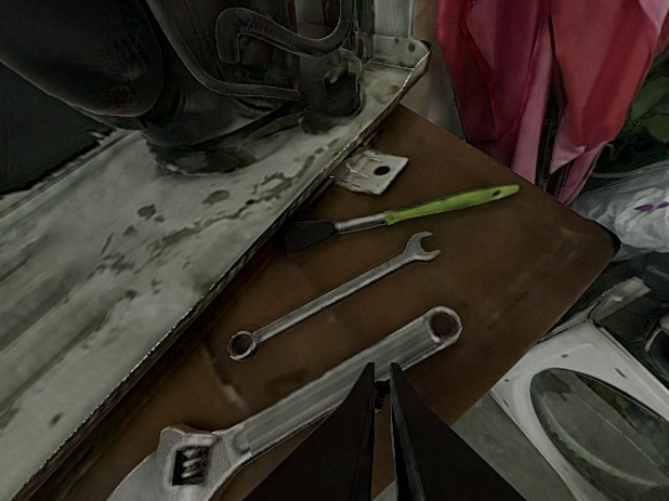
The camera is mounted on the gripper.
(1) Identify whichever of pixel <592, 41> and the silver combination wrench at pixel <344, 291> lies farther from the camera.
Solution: It's pixel <592, 41>.
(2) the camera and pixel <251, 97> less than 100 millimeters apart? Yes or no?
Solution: no
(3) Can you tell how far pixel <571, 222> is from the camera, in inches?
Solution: Maybe 6.3 inches.
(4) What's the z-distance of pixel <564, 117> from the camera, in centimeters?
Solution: About 46.6 centimeters from the camera.
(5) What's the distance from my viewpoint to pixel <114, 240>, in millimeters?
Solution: 191 millimeters.
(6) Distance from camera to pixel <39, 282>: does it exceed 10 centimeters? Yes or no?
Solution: yes
